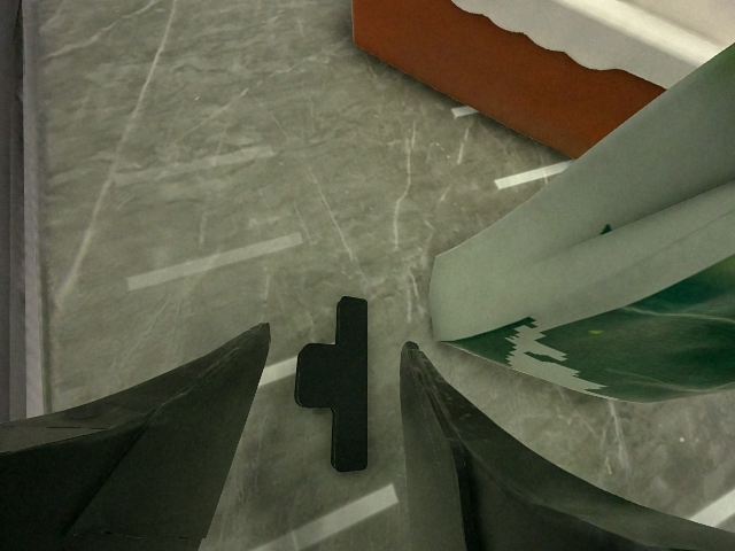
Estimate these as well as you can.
Of the black t-shaped slab @ 339,386 and the spot at 727,226, which is a longer way from the camera?
black t-shaped slab @ 339,386
How far off is the spot at 727,226 from the black t-shaped slab @ 339,386? (Unit: mm) Just the number.
170
How far is the spot at 388,200 from where the picture was taken? (Unit: mm) Just the number.
254
Along the viewing direction, how far away is the spot at 520,262? (Unit: mm) Just the number.
151
Does the gap between the lens and the spot at 620,457 exceed 300 millimetres?
No
Who's closer to the camera, the spot at 369,111 or the spot at 236,463?
spot at 236,463
Find the real distance, not the image one, between the spot at 620,457 and the spot at 369,111. (Unit: mm) Just the number.
321
Is it more than 80 millimetres from the camera to the spot at 493,237?
Yes
